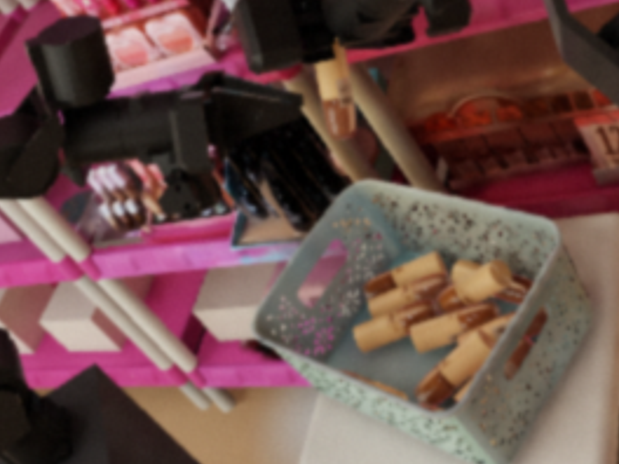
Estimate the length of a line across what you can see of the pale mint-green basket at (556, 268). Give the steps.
Real span: about 28.2 cm
Edge pixels: (302, 239), (565, 370)
Span in the image = sqrt((565 - 302)^2 + (370 - 239)^2) = 294 px
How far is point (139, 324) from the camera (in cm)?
168.4
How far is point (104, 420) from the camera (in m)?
1.018
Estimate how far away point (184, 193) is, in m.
0.870
